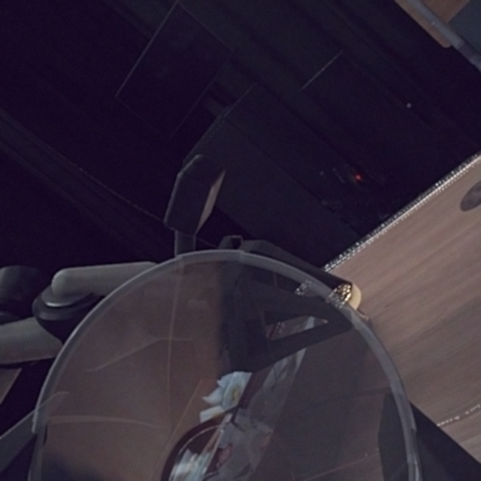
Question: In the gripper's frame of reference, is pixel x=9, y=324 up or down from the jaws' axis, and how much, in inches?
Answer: Shift 6.0 in down.

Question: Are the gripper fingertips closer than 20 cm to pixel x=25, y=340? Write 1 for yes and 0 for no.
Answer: 0

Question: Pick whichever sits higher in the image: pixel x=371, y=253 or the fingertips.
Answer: In the image, pixel x=371, y=253 appears higher than the fingertips.

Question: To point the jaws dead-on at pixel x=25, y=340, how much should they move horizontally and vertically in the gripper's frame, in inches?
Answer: The in-plane displacement from the gripper axis to pixel x=25, y=340 amounts to 5.8 in to the left and 6.1 in down.

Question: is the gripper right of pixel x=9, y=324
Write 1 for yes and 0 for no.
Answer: 1

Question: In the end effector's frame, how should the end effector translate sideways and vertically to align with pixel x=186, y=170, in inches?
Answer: Move the gripper 1.3 in to the left and 1.5 in down.

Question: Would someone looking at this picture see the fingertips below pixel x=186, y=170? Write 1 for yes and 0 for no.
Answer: 1.

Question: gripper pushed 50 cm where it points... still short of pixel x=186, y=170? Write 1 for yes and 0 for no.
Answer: 0

